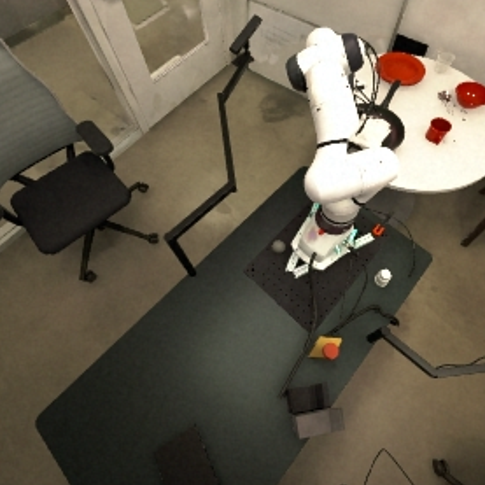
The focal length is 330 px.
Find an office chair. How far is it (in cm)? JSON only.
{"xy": [11, 112], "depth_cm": 145.9}
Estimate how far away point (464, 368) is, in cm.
84.8
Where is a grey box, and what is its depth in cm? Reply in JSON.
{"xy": [307, 421], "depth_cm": 85.4}
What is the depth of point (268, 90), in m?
2.775
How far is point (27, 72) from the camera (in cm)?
140.3
